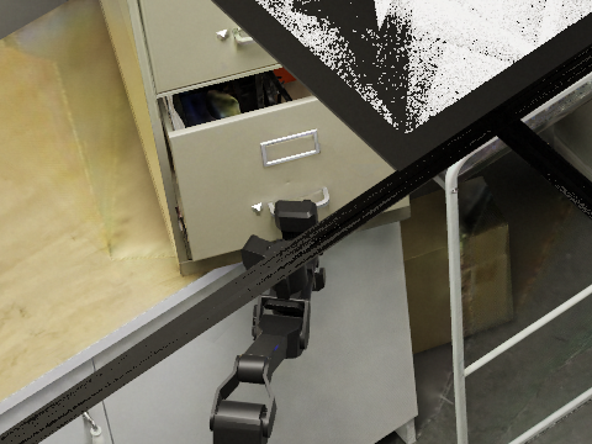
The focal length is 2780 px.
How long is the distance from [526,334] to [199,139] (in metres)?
1.118

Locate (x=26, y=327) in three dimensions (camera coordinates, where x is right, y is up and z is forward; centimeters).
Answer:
(-42.7, -16.7, 441.1)

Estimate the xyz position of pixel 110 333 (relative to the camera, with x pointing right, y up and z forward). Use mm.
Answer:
(-292, -176, 4389)

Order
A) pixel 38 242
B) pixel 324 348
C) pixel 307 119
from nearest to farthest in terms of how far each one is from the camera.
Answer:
pixel 307 119 → pixel 38 242 → pixel 324 348

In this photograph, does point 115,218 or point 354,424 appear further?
point 354,424

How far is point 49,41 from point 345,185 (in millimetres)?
772

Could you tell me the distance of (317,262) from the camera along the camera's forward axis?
13.694 ft

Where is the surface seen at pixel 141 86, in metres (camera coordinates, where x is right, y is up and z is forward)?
(-0.231, 0.202, 4.155)

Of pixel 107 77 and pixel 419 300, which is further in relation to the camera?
pixel 419 300

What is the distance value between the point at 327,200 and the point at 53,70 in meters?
0.727

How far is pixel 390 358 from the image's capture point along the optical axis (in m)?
5.004

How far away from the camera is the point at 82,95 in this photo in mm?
4703

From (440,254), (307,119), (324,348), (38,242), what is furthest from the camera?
(440,254)

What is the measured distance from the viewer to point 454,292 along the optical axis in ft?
15.568

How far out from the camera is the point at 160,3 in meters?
3.955

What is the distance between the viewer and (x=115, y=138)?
15.216ft

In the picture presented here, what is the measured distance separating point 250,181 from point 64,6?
79.0cm

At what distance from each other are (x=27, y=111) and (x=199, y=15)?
77.2cm

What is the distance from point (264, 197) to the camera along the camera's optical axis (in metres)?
4.227

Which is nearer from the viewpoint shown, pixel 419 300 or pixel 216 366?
pixel 216 366

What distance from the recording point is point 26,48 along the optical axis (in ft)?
15.684

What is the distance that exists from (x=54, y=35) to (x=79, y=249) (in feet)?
1.559

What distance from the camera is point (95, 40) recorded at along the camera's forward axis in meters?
4.779
